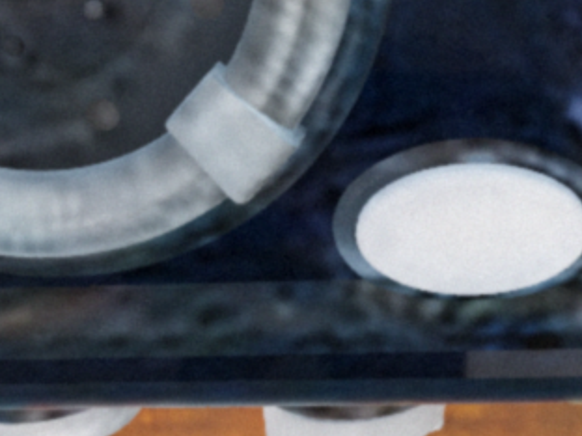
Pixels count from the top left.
What is the depth value of point <530, 177>?
A: 0.03 m
B: 0.08 m
C: 0.05 m
D: 0.13 m
D
I'd like the distance from the camera to point <297, 390>.
A: 0.02 m
B: 0.15 m
C: 0.03 m
D: 0.07 m
B
Is point <101, 392> nearer than 0.1 m to the camera or not?
A: No
B: Yes
A
Along the viewing direction, how far away is point <79, 166>?
A: 0.29 m
B: 0.14 m
B
